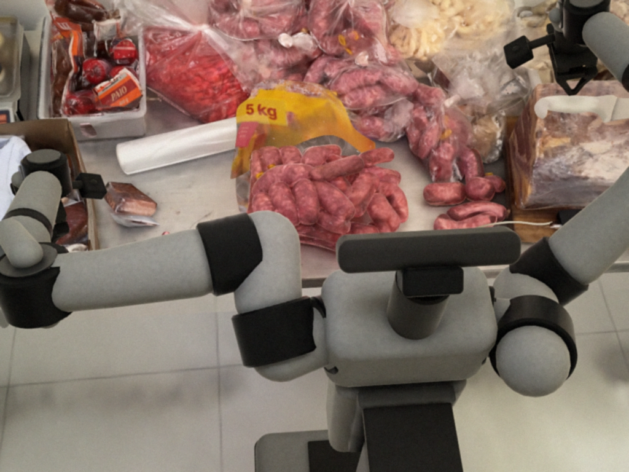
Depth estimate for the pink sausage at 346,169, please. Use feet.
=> Maybe 4.5 ft.
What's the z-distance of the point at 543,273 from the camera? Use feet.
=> 3.0 ft from the camera.
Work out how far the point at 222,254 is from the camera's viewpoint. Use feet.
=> Roughly 2.6 ft.
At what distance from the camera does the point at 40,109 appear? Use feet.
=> About 4.8 ft from the camera.
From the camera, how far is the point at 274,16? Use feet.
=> Around 4.8 ft.
